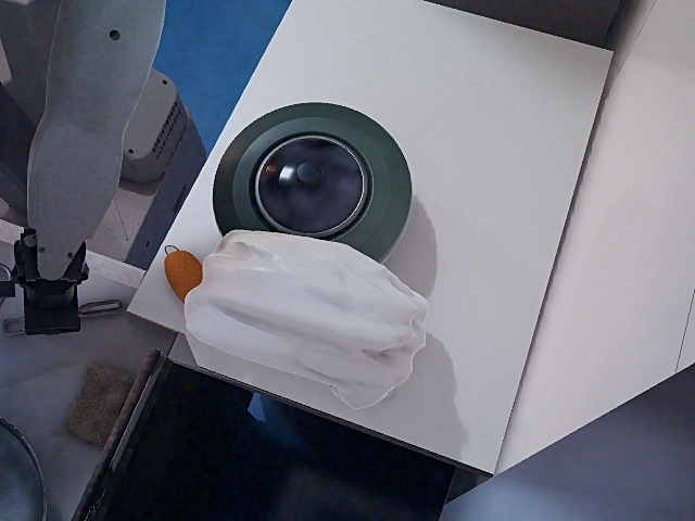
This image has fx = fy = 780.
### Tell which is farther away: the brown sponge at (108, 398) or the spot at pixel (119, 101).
the brown sponge at (108, 398)

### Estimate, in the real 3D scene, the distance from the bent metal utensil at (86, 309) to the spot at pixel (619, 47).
about 91.6 cm

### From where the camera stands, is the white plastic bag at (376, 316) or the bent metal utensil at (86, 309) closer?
the white plastic bag

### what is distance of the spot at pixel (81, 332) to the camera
about 110.7 cm

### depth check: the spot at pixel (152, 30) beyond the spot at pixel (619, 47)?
no

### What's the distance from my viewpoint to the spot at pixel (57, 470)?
about 104.3 cm

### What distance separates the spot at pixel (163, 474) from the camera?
about 126.8 cm

